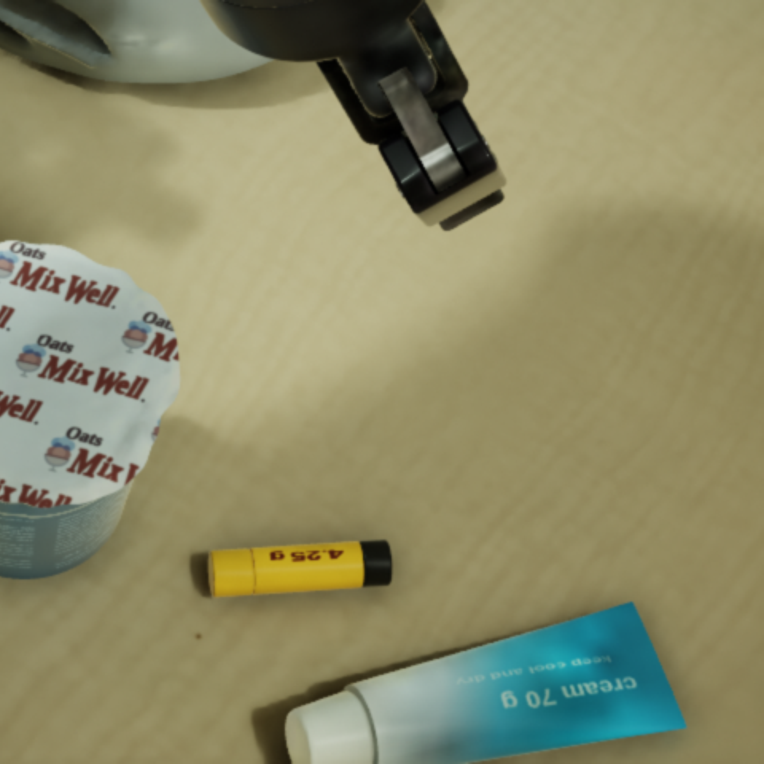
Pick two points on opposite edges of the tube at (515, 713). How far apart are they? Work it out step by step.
Real size ≈ 4.0 cm
Opposite edges: (495, 642), (527, 754)
Apparent size = sqrt((527 - 495)^2 + (754 - 642)^2) = 116 px
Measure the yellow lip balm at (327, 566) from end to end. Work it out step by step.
Real size ≈ 4.7 cm
Opposite edges: (254, 571), (391, 562)
Apparent size = sqrt((391 - 254)^2 + (571 - 562)^2) = 137 px
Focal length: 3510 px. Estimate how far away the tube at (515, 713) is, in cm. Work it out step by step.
Depth = focal length * real size / apparent size = 3510 * 4.0 / 116 = 121.0 cm
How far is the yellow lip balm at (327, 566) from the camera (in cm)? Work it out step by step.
Depth = focal length * real size / apparent size = 3510 * 4.7 / 137 = 120.4 cm
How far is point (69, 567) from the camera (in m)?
1.195
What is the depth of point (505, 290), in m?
1.267
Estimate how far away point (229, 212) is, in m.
1.271
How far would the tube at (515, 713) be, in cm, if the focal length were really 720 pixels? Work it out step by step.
Depth = focal length * real size / apparent size = 720 * 4.0 / 116 = 24.8 cm
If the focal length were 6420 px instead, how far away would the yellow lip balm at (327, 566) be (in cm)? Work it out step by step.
Depth = focal length * real size / apparent size = 6420 * 4.7 / 137 = 220.2 cm
